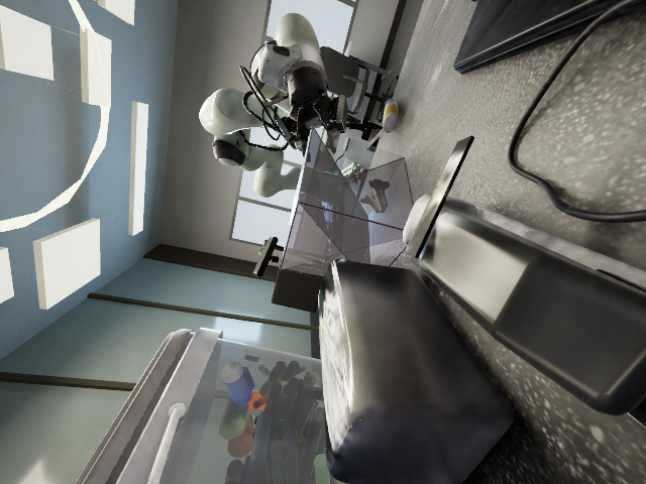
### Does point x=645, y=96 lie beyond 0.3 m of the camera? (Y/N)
N

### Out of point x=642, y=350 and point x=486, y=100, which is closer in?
Point x=642, y=350

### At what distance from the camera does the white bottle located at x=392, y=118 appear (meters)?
Roughly 0.467 m

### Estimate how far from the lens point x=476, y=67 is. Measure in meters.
Roughly 0.254 m

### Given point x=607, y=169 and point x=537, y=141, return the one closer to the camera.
Point x=607, y=169

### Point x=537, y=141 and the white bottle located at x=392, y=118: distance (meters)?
Roughly 0.334 m

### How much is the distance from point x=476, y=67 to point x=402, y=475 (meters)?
Roughly 0.355 m

